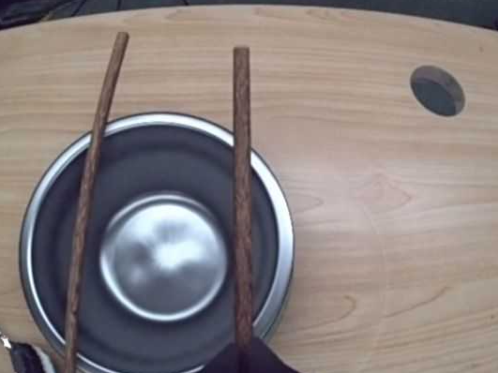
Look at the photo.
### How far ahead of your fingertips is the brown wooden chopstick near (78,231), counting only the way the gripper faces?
5.0 cm

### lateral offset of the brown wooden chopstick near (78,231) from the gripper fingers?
Left by 7.8 cm

